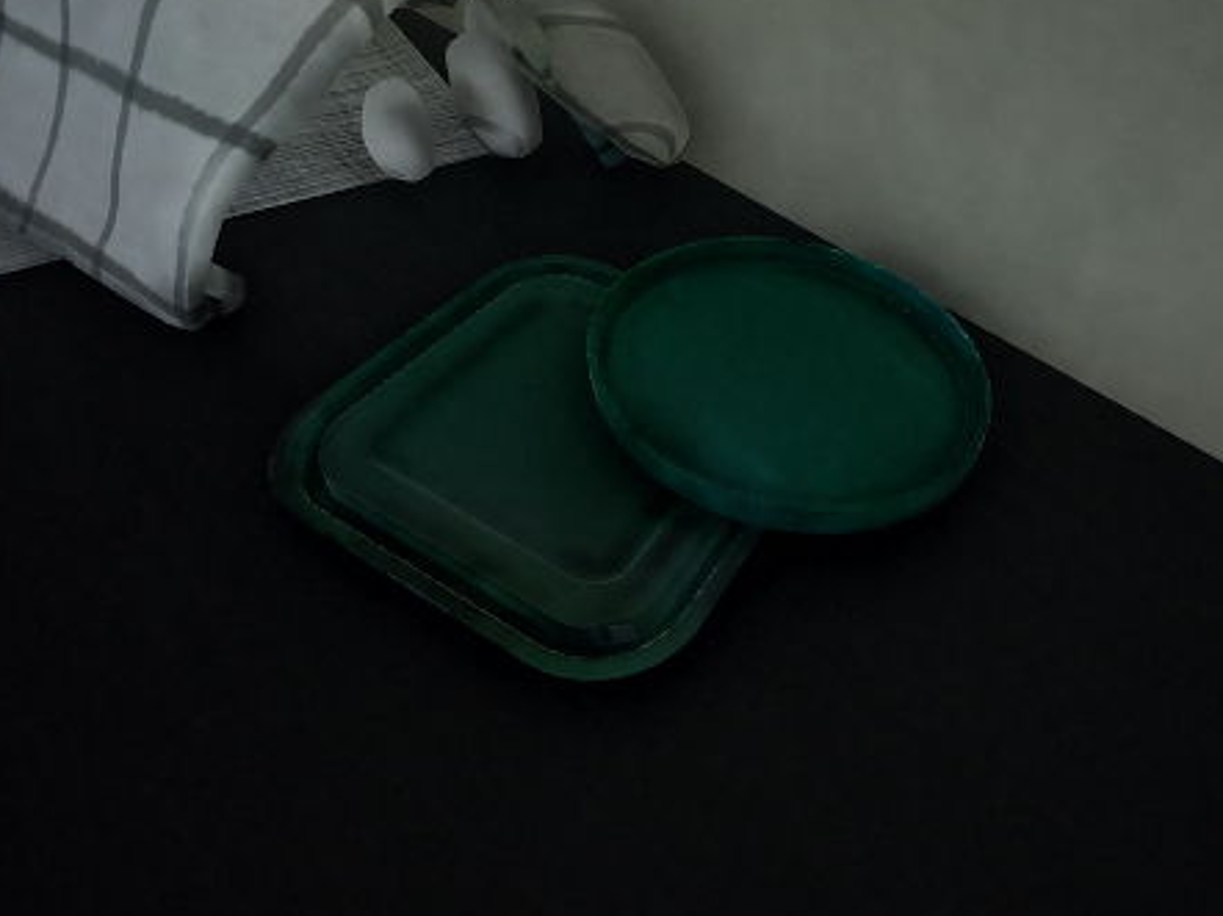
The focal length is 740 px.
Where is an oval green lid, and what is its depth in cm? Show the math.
Position in the image: (729, 419)
Endpoints: (592, 320), (978, 449)
Apparent size = √((978 - 592)² + (449 - 320)²) = 407 px
True size ≈ 8.7 cm
Depth = focal length × true size / apparent size = 740 × 8.7 / 407 = 15.8 cm
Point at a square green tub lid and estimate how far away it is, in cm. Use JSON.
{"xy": [485, 427], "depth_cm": 14.8}
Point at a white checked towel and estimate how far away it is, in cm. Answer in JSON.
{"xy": [142, 40], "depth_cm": 15.4}
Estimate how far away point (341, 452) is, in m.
0.139
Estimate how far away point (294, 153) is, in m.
0.217
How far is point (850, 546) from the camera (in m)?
0.142
